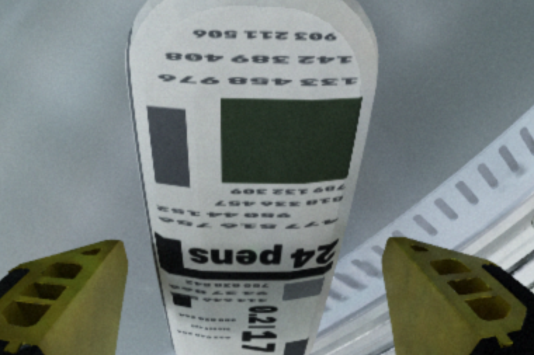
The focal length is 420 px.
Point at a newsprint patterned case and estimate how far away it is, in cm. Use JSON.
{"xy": [235, 124], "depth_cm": 9.4}
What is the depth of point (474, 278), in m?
0.100
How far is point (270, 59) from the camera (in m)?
0.086
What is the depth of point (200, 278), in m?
0.124
